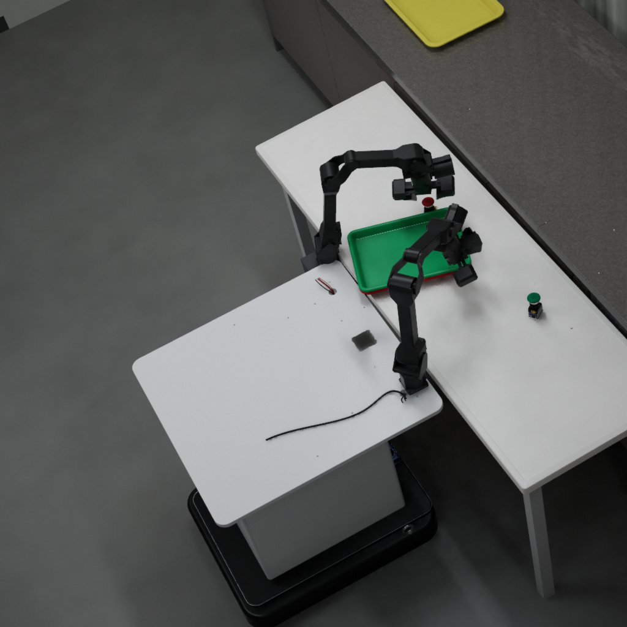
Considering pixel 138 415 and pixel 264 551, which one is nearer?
pixel 264 551

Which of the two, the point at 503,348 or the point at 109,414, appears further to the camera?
the point at 109,414

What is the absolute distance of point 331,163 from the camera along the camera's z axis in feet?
13.533

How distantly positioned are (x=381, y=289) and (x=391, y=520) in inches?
30.61

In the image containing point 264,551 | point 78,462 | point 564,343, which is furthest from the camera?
point 78,462

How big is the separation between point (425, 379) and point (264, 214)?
1.764 meters

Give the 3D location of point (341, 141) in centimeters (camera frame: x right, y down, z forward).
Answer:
(9.4, -57.0, 468.9)

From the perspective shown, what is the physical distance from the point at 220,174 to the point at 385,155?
1812mm

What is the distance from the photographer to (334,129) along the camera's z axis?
4734 millimetres

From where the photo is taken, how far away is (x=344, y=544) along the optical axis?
445.9 cm

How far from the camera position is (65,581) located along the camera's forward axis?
185.30 inches

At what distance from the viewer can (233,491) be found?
391.8cm

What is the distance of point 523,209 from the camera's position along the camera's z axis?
13.844 ft

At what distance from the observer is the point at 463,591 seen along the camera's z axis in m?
4.405

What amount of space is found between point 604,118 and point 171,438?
1.659 m

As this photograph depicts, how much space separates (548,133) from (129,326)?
5.998 feet

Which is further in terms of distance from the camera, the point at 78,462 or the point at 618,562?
the point at 78,462

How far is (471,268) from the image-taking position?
4.024 meters

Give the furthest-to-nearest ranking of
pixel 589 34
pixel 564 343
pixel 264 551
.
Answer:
pixel 589 34, pixel 264 551, pixel 564 343

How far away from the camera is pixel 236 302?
533.4 centimetres

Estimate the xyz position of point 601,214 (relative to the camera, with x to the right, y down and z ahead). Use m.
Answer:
(0.845, -0.290, 4.149)

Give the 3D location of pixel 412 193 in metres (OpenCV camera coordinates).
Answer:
(0.297, -0.361, 4.242)

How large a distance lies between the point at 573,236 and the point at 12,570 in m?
2.184
